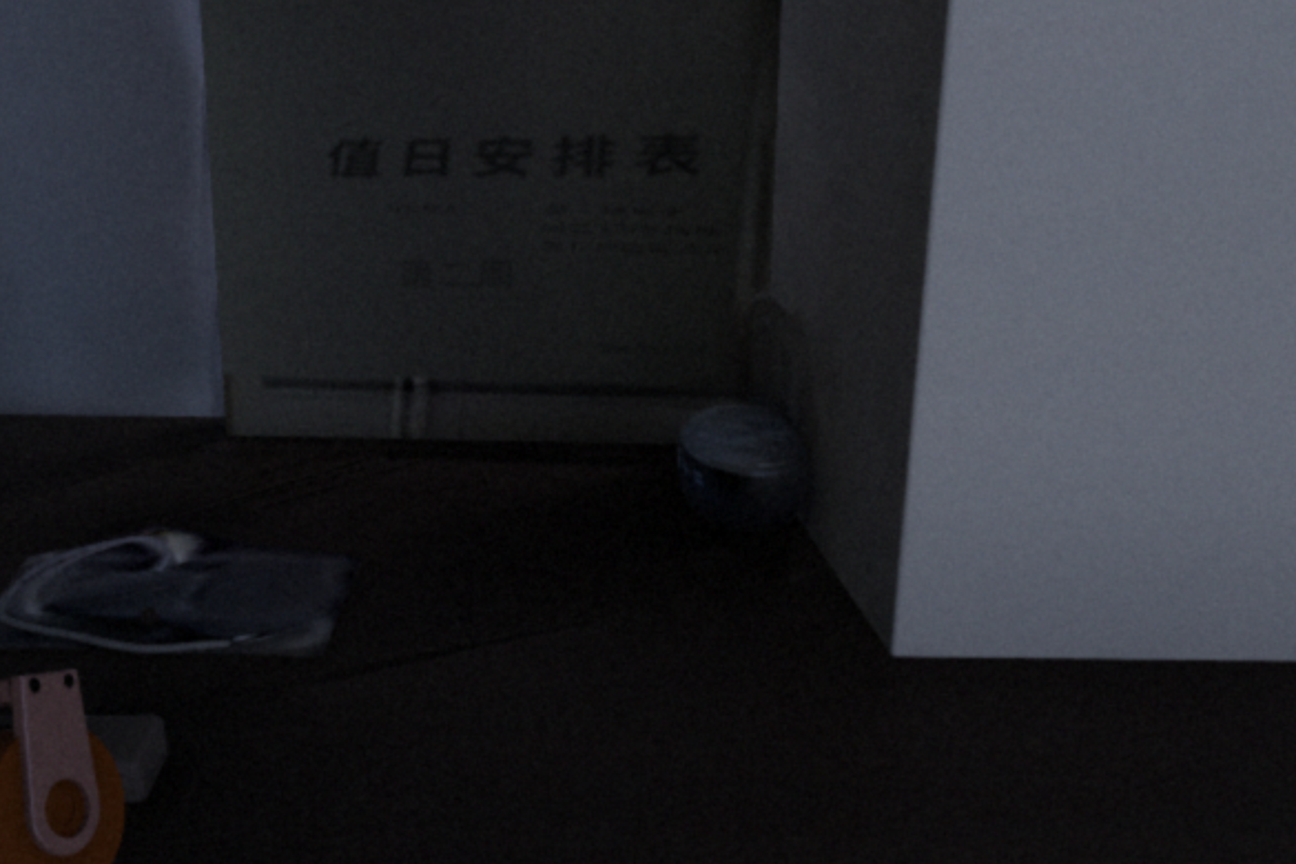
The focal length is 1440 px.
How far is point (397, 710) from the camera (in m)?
0.753
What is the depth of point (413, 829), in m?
0.672
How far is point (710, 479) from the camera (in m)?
0.880
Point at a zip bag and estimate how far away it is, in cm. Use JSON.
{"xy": [87, 603], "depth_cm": 84.8}
